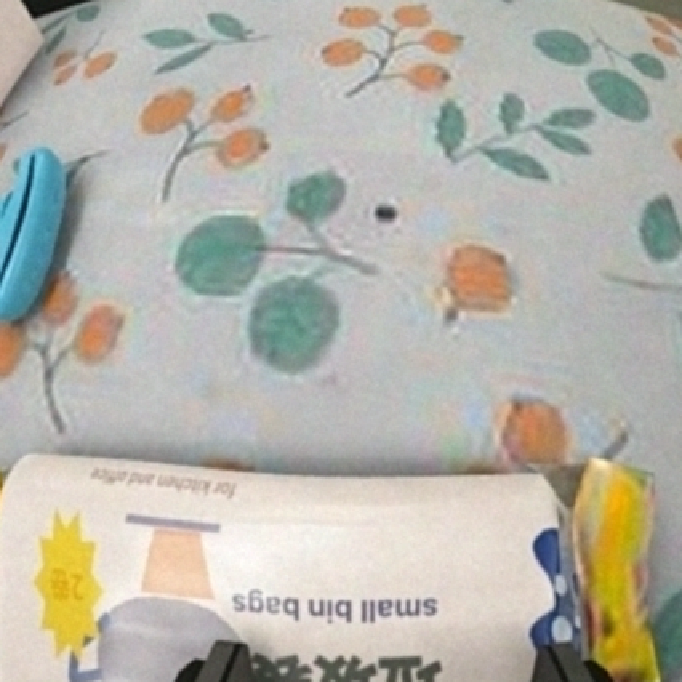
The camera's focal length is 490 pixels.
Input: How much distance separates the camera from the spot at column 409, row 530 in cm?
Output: 10.7
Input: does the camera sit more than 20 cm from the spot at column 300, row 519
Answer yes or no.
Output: No.
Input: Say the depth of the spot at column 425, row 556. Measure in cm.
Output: 10.5
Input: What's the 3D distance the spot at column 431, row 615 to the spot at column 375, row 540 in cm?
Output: 2.3
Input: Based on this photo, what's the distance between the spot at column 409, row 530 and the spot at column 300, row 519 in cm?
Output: 2.6
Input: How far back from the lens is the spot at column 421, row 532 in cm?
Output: 10.6
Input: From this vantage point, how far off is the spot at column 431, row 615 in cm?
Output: 9.9
